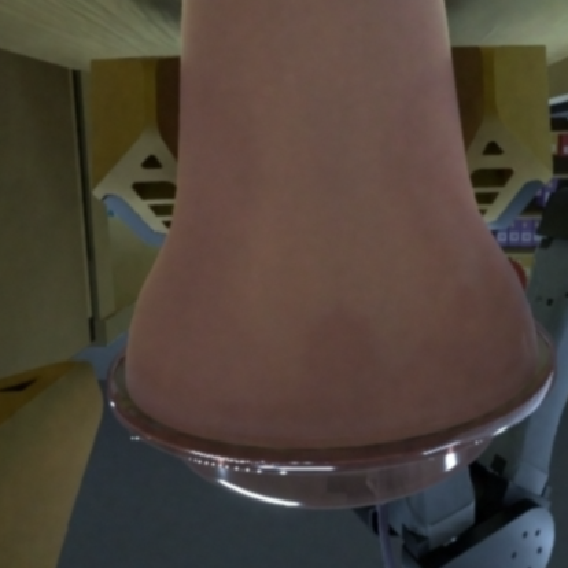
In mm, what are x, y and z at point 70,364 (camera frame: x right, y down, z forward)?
(-39, 13, 97)

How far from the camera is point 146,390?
79 millimetres

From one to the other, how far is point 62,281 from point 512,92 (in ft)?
0.729

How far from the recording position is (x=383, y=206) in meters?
0.068

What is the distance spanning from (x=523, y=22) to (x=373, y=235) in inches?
5.38

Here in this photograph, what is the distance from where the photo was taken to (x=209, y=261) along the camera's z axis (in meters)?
0.074

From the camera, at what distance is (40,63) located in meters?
0.211

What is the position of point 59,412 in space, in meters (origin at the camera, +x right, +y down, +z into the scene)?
(-0.038, 0.021, 0.092)

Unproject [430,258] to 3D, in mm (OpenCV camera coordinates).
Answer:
(22, -4, 68)

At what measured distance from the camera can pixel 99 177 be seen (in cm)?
10.9

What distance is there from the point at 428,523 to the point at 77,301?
0.247 metres

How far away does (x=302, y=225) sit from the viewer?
0.068 meters

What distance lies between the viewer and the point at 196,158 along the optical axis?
0.256 ft

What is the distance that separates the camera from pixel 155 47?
18.5 centimetres

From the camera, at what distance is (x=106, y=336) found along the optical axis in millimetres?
275
